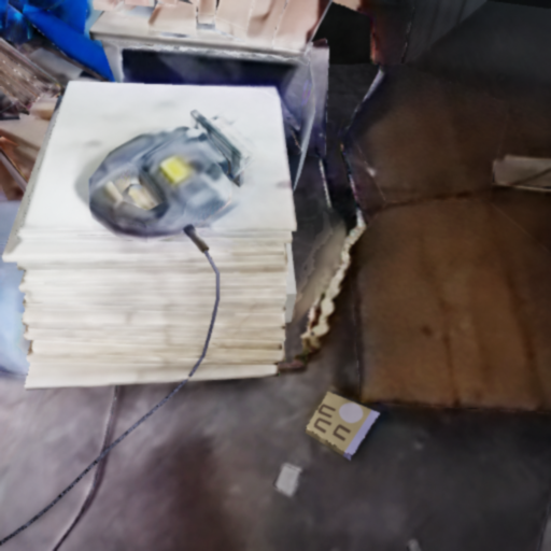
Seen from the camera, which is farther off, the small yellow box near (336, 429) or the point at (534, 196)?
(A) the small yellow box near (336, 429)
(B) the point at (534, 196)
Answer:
B
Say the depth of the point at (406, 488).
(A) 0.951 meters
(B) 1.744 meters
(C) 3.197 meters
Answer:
A
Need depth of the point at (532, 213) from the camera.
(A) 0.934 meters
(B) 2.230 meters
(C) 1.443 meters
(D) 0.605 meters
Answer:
C
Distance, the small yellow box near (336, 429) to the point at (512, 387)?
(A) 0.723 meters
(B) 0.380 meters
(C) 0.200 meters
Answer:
B
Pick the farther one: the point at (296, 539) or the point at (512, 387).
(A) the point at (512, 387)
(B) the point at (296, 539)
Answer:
A
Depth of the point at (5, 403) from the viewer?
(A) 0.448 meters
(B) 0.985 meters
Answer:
B
